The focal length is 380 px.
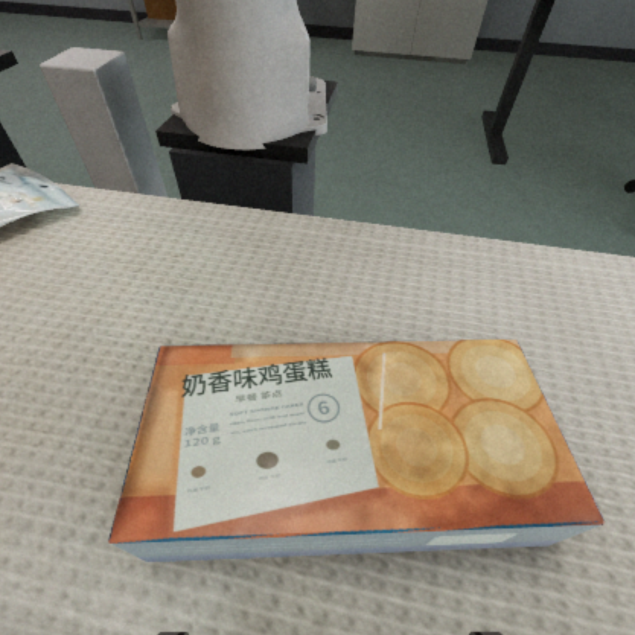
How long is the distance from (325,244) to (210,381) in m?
0.183

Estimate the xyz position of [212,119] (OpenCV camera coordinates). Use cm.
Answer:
(-10.9, -20.1, 40.6)

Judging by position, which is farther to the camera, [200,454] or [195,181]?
[195,181]

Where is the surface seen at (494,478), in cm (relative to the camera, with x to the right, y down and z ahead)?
(7.2, 6.7, 15.1)

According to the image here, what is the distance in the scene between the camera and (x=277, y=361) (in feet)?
0.615

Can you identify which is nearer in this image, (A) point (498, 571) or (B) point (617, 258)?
(A) point (498, 571)

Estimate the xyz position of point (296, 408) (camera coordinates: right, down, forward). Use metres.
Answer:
(-0.010, 0.043, 0.170)

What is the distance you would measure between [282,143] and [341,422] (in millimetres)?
343

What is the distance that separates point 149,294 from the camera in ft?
0.914

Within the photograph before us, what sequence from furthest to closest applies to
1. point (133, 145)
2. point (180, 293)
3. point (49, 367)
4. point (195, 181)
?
point (133, 145) > point (195, 181) > point (180, 293) > point (49, 367)

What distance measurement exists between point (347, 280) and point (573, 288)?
174 millimetres

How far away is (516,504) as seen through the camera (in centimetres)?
14.5

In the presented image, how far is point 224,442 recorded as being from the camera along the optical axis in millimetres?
158

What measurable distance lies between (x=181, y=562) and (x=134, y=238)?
25.7 centimetres

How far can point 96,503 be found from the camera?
179 mm

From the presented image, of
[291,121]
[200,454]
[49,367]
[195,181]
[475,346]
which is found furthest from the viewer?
[195,181]

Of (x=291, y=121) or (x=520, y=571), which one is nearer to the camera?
(x=520, y=571)

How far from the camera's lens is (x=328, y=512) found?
0.140m

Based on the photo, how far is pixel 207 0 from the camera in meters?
0.343

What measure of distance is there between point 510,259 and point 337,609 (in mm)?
283

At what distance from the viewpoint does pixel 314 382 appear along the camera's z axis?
0.589 ft

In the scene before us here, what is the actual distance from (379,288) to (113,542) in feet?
0.743

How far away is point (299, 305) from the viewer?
0.276m
